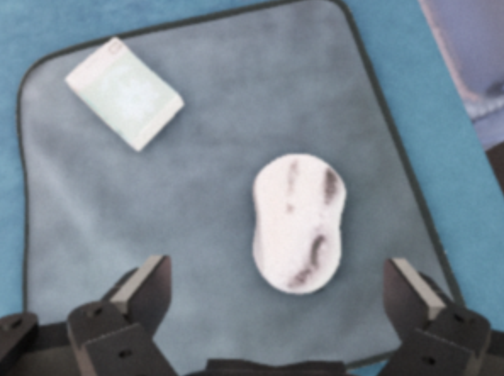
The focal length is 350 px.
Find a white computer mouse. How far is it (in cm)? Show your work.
Position in the image: (284, 205)
Opposite edges: (299, 154), (299, 292)
Apparent span = 292 - 154 = 138 px
Real span: about 9.6 cm
Distance from the camera = focal length * real span / apparent span = 350 * 9.6 / 138 = 24.3 cm
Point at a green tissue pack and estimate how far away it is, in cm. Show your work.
Position in the image: (106, 92)
Opposite edges: (88, 57), (161, 127)
Apparent span = sqrt((161 - 88)^2 + (127 - 57)^2) = 101 px
Real span: about 8.4 cm
Distance from the camera = focal length * real span / apparent span = 350 * 8.4 / 101 = 29.1 cm
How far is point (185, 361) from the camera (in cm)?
22.7
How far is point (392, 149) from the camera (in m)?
0.270
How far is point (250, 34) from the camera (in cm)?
30.7
